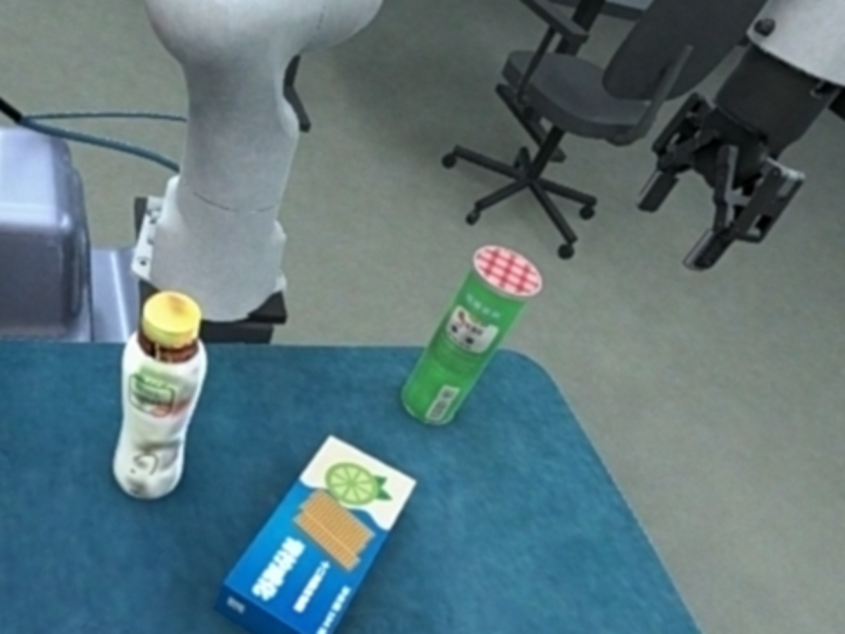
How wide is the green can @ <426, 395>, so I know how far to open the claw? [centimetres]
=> Approximately 6.3cm.
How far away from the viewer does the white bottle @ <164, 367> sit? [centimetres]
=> Approximately 52.6cm.
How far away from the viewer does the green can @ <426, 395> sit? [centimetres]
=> Approximately 78.9cm.
